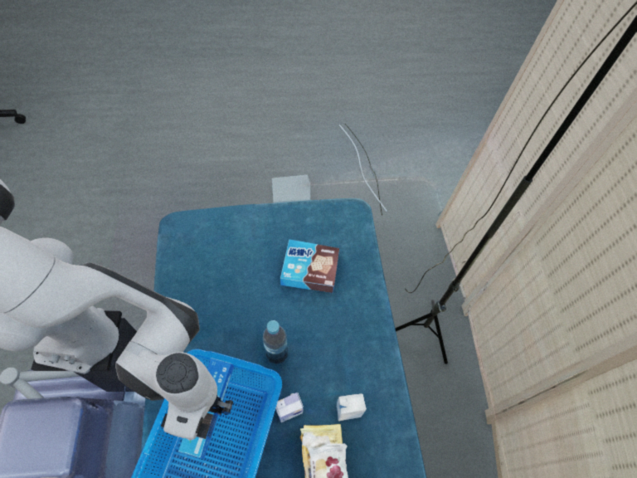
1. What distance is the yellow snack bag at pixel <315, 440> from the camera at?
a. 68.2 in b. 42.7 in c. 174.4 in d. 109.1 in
b
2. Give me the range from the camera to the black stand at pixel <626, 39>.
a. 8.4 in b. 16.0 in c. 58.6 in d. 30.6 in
d
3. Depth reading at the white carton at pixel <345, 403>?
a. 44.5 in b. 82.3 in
a
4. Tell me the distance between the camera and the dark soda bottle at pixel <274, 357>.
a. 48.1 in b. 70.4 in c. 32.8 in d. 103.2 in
a
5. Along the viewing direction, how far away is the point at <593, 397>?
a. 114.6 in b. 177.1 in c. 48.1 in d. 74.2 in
c
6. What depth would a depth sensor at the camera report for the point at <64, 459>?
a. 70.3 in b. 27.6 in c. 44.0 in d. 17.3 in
c
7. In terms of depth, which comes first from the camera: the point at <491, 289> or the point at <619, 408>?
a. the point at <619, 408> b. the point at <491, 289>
a
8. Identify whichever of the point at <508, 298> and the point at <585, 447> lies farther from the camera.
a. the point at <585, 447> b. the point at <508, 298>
b
